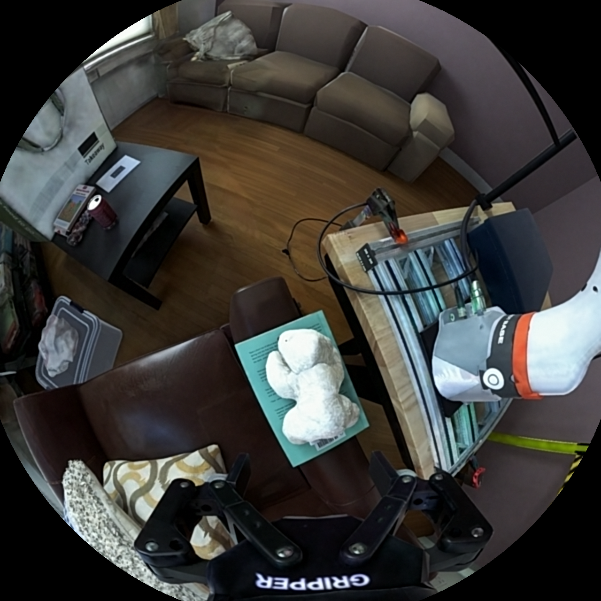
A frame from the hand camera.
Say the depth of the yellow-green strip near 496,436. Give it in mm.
approx. 895 mm
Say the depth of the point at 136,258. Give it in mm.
approx. 770 mm
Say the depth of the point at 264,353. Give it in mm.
approx. 346 mm
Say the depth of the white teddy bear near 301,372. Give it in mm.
approx. 273 mm
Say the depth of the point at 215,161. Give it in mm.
approx. 1198 mm
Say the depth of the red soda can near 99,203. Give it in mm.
approx. 421 mm
